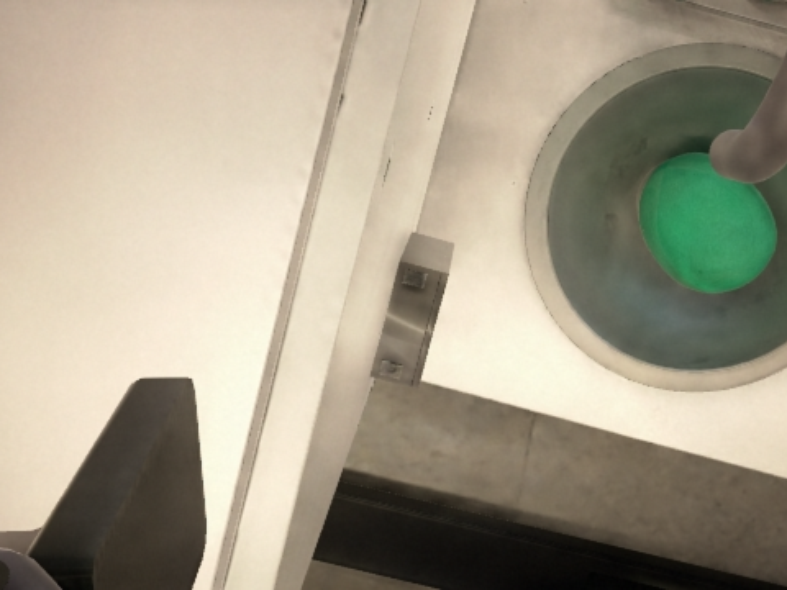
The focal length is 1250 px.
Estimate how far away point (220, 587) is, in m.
0.224
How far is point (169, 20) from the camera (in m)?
0.202
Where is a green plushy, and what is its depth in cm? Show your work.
Position in the image: (714, 254)
Edge pixels: (643, 186), (767, 266)
Size in pixels = √((767 − 643)² + (266 − 186)²) = 148 px
Actual size ≈ 7.2 cm
Distance = focal length × actual size ÷ size in pixels = 1250 × 7.2 ÷ 148 = 60.8 cm
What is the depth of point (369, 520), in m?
1.069
